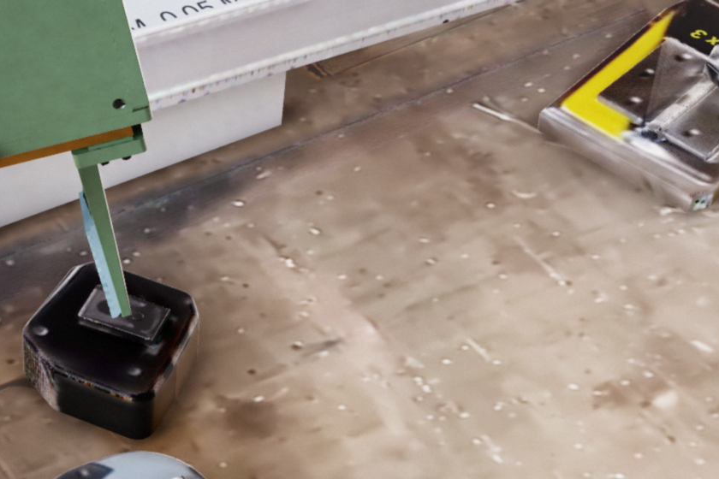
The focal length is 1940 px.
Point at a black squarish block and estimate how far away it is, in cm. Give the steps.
Location: (105, 390)
Opposite edges: (32, 317), (187, 376)
Apparent size = sqrt((187 - 32)^2 + (376 - 317)^2) = 166 px
Real size: about 7.4 cm
Distance = focal length * real size / apparent size = 1940 * 7.4 / 166 = 86.5 cm
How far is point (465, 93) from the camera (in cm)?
105.9
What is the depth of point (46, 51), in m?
0.64
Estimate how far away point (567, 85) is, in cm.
107.1
